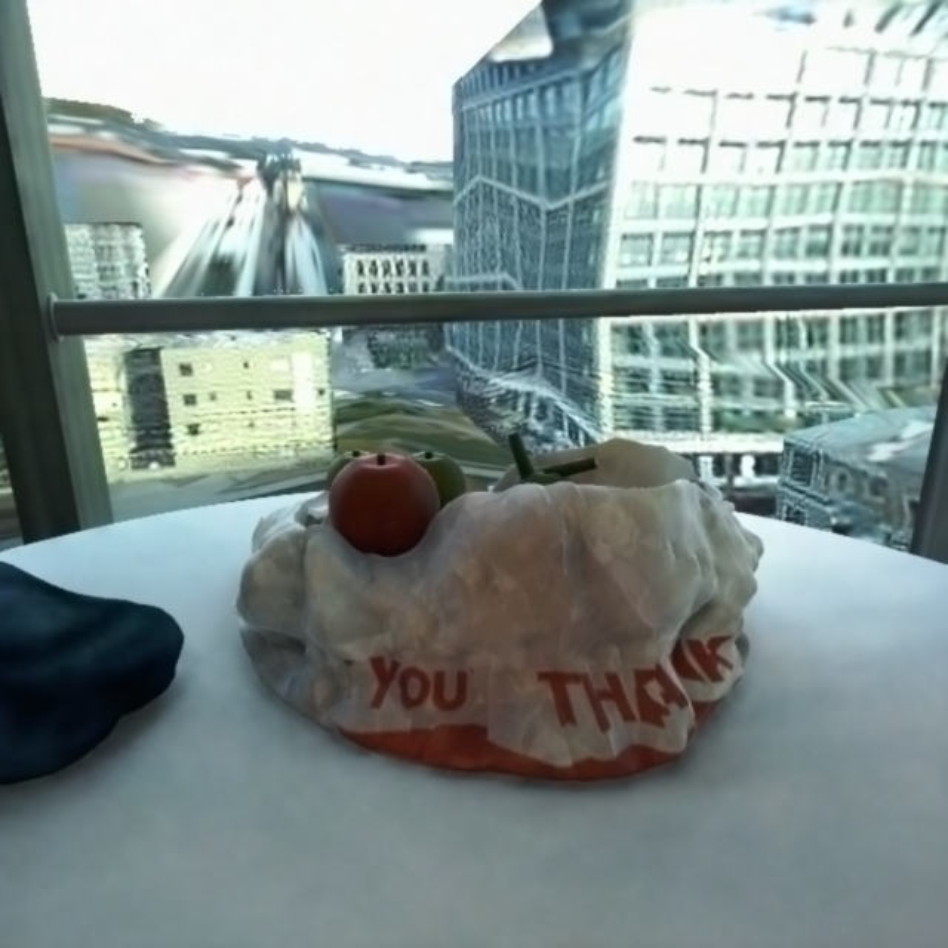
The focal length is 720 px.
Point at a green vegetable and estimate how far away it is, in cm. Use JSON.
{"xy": [526, 473], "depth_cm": 47.0}
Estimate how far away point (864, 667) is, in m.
0.44
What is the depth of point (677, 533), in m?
0.38
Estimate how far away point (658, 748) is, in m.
0.35
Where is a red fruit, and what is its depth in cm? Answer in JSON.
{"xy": [391, 485], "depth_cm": 40.2}
